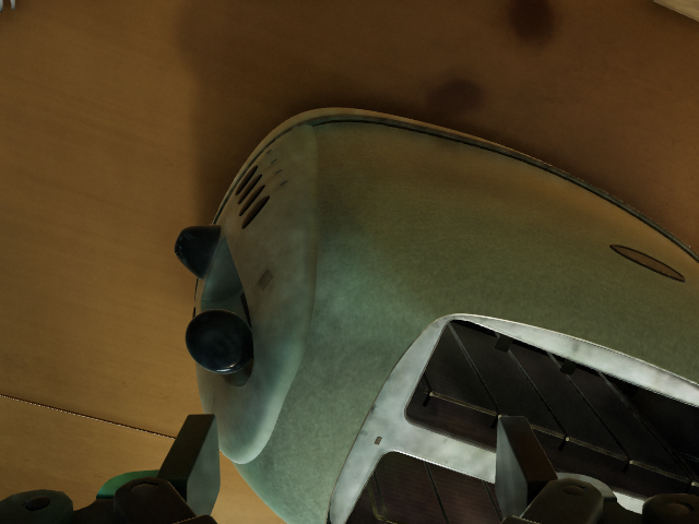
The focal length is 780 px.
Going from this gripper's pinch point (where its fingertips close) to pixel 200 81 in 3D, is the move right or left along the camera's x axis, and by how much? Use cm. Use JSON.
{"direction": "left", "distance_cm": 7.5}

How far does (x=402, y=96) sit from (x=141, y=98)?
12.9 centimetres

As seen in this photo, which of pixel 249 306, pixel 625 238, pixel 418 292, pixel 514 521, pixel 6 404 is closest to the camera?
pixel 514 521

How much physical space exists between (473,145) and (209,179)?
0.440 feet

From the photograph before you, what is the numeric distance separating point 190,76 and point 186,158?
0.041 meters

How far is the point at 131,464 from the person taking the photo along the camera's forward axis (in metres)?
0.444

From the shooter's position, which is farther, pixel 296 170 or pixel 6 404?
pixel 6 404

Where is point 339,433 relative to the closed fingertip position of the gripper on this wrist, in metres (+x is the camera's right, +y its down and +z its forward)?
(-0.005, 0.006, 0.032)

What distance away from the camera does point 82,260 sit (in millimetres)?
402

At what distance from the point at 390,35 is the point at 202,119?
4.01 inches

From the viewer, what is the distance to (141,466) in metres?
0.445

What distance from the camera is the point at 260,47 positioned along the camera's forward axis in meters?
0.378

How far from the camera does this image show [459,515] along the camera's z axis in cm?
32.0

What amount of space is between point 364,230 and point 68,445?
10.55 inches

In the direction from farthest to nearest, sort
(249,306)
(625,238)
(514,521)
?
(625,238), (249,306), (514,521)

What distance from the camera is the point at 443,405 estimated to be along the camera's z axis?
27.8 cm

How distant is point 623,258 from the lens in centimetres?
27.5

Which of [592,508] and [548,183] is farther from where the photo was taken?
[548,183]

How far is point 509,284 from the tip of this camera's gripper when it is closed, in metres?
0.071

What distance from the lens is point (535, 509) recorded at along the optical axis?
148 millimetres

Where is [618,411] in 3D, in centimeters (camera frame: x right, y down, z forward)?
(12.3, 6.8, 35.5)

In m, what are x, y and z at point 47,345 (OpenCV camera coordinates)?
(-0.161, 0.045, 0.415)

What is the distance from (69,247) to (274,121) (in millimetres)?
124

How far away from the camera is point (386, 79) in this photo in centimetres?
39.0

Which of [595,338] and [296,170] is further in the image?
[296,170]

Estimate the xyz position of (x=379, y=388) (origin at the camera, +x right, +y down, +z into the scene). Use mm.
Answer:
(9, 38, 236)

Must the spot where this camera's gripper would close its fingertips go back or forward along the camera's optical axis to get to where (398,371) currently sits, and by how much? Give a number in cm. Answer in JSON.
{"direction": "forward", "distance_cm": 3.6}
